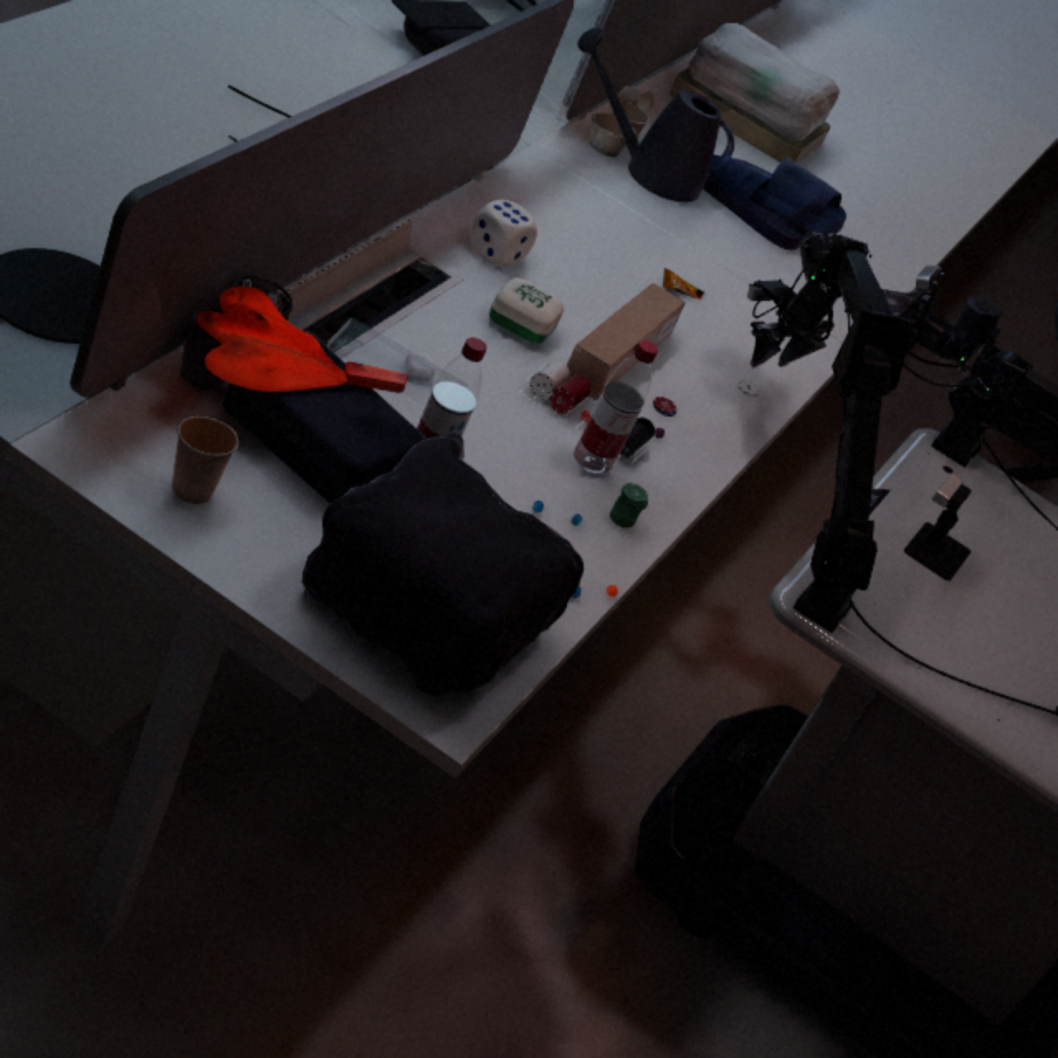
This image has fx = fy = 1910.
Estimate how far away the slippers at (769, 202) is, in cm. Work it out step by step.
Physical size ≈ 15.0 cm
Edges: (753, 228), (796, 163)
Size in the image = √((796 - 753)² + (228 - 163)²) = 78 px
Distance from the camera = focal length · physical size / size in the image = 1910 · 15.0 / 78 = 367.3 cm
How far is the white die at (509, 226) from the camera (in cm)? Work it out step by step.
Physical size ≈ 10.7 cm
Edges: (480, 256), (526, 210)
Size in the image = √((526 - 480)² + (256 - 210)²) = 65 px
Distance from the camera = focal length · physical size / size in the image = 1910 · 10.7 / 65 = 314.4 cm
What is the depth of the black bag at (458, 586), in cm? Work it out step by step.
Physical size ≈ 28.8 cm
Edges: (356, 486), (522, 648)
Size in the image = √((522 - 356)² + (648 - 486)²) = 232 px
Distance from the camera = focal length · physical size / size in the image = 1910 · 28.8 / 232 = 237.1 cm
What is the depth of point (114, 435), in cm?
250.7
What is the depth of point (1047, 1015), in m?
3.198
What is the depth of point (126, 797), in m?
2.629
